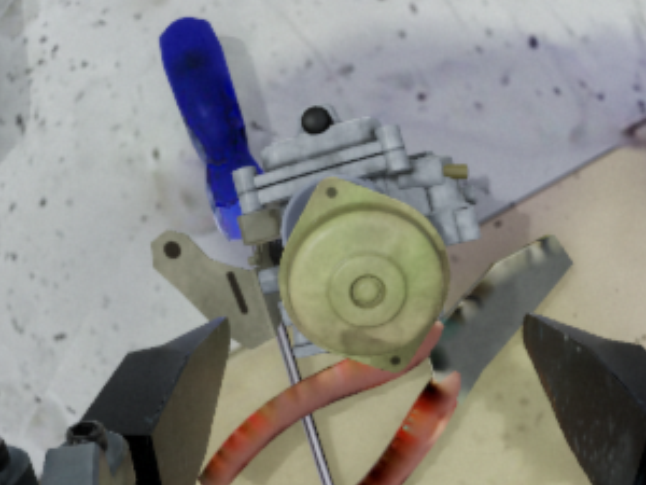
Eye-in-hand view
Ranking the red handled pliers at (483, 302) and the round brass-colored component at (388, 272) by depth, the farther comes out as the red handled pliers.
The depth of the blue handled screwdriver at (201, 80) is 22.8cm.
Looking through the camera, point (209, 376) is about 10.7cm away.
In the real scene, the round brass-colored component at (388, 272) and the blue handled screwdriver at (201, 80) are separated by 12.2cm, point to point.
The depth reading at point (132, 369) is 8.8cm.
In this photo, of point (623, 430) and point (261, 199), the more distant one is point (261, 199).
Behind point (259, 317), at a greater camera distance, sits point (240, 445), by 3.4cm.
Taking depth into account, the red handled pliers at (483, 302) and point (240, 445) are 11.7cm apart.
